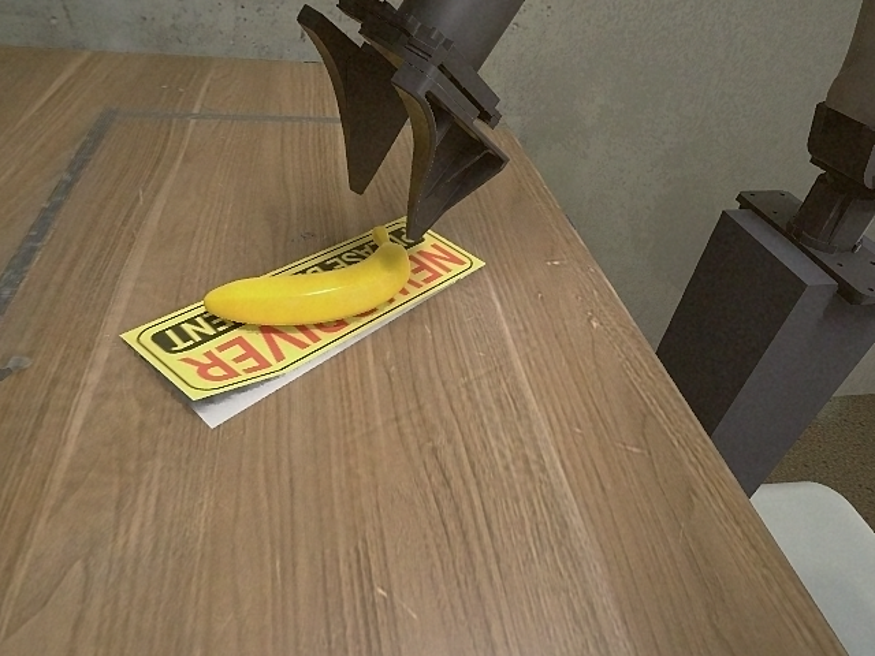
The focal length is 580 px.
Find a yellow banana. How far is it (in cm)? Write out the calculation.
Position in the image: (369, 275)
Edge pixels: (235, 321), (407, 255)
Size in the image = √((407 − 235)² + (321 − 255)²) = 184 px
Real size ≈ 13.5 cm
Depth = focal length × real size ÷ size in the image = 580 × 13.5 ÷ 184 = 42.6 cm
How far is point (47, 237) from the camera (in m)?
0.474
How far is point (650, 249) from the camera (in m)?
1.229
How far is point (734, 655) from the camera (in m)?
0.277
